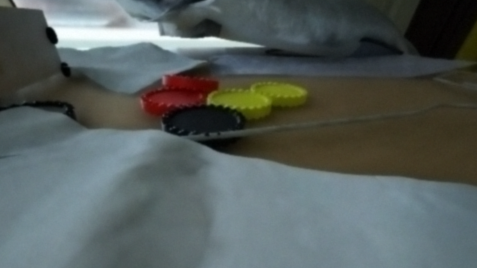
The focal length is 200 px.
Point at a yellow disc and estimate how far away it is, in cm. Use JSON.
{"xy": [249, 103], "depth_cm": 9.9}
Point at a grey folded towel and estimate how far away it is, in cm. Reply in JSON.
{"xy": [276, 16], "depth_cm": 17.8}
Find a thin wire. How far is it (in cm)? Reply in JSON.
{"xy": [281, 129], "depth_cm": 7.0}
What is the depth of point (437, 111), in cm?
11.3
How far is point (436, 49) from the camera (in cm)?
96.1
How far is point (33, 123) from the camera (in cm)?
6.6
